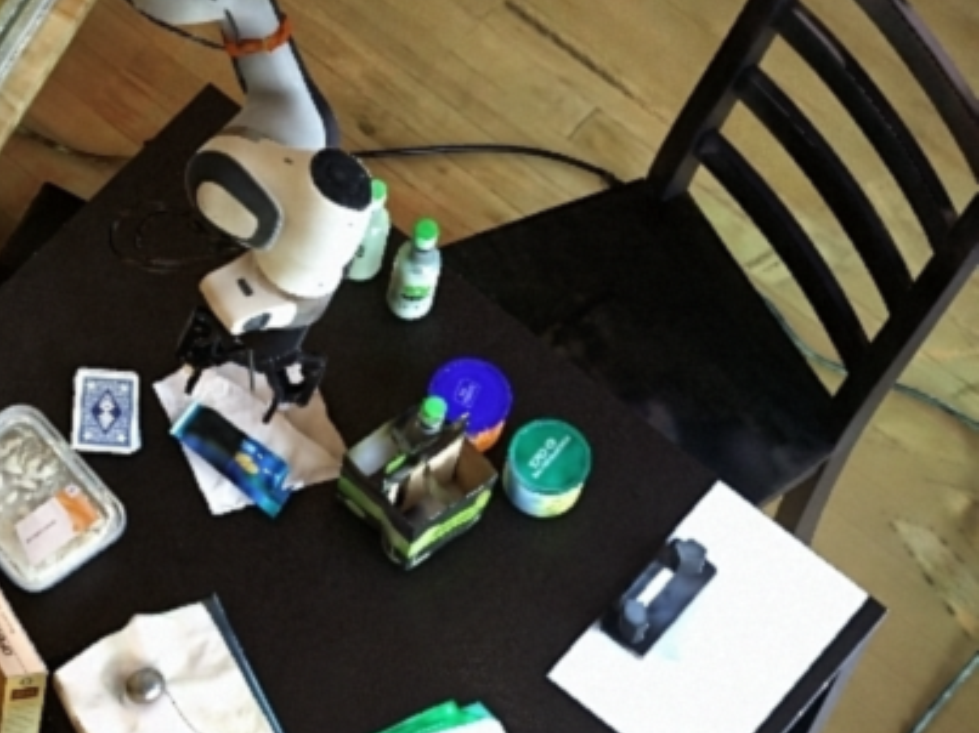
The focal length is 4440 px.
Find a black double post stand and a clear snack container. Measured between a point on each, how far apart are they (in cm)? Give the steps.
Black double post stand: pixel (630, 620), depth ≈ 459.3 cm
Clear snack container: pixel (6, 457), depth ≈ 459.1 cm
Offset in the image plane ≈ 66.7 cm
Depth offset = 459.3 − 459.1 = 0.2 cm
Straight-line distance = √(offset in the image plane² + depth offset²) = √(66.7² + 0.2²) = 66.7 cm
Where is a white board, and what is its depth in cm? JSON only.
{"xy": [669, 719], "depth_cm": 460.0}
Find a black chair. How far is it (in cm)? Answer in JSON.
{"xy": [661, 324], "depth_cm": 514.5}
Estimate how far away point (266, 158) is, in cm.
426.0
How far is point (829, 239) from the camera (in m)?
5.745
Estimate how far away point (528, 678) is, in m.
4.611
